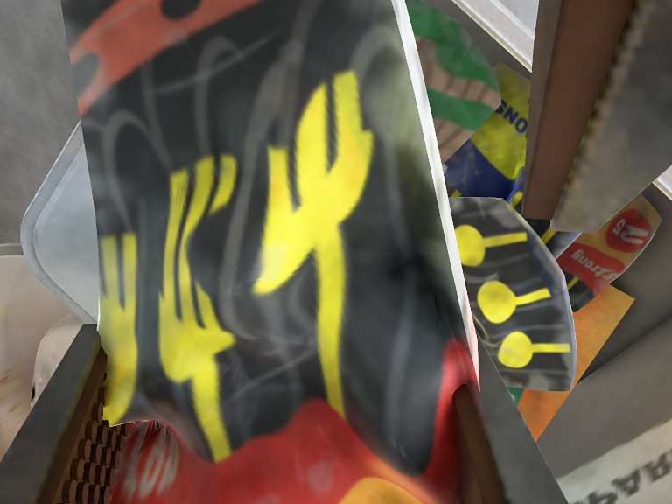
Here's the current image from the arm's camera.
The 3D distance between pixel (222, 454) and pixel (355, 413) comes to 2.6 centimeters.
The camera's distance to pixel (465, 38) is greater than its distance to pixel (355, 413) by 21.2 centimeters.
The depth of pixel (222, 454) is 11.4 centimeters.
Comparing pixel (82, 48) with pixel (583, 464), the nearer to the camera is pixel (82, 48).
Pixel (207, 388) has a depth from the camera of 10.9 centimeters.
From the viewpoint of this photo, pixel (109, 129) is 11.1 centimeters away.
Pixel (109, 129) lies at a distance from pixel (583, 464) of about 34.1 centimeters.
